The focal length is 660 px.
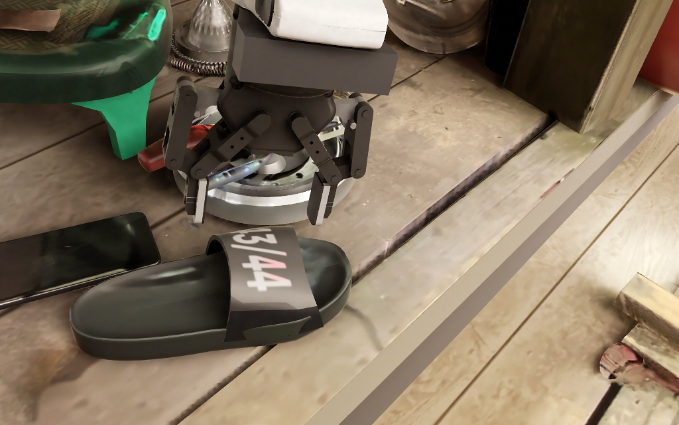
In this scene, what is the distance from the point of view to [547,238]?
3.073 feet

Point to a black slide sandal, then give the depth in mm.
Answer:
(231, 298), 484 mm

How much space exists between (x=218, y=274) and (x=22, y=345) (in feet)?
0.517

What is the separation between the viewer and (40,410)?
0.469 meters

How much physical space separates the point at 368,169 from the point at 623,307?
1.275ft

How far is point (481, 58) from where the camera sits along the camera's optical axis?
2.972ft

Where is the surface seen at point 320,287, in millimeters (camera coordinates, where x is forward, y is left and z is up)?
(543, 16, -62)

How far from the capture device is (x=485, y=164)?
733 mm

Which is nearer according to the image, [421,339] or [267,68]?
[267,68]

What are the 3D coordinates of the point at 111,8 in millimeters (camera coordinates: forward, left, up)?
(664, 230, 206)

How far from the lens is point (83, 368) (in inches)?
19.58

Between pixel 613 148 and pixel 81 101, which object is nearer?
pixel 81 101

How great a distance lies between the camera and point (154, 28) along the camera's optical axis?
64.3 cm

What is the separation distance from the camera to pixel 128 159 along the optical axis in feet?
2.225

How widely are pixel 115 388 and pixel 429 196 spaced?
356mm

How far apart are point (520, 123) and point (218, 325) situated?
469mm

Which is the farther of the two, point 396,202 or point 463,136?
point 463,136

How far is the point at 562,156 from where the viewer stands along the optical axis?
757 mm
